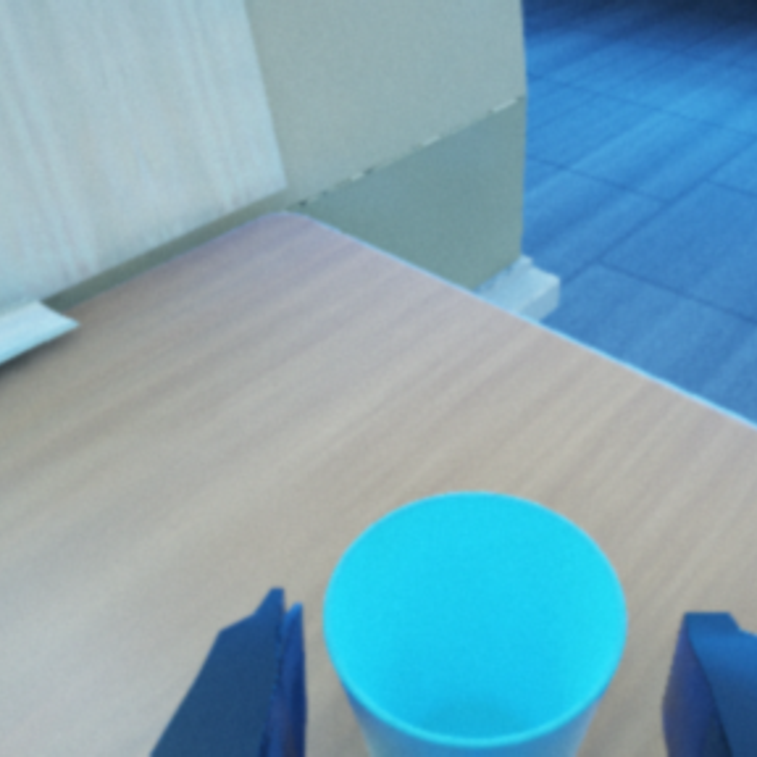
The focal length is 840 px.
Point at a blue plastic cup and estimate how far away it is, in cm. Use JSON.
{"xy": [469, 653], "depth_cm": 15.8}
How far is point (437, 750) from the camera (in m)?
0.107
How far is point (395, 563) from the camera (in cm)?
13.9
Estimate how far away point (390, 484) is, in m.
0.214
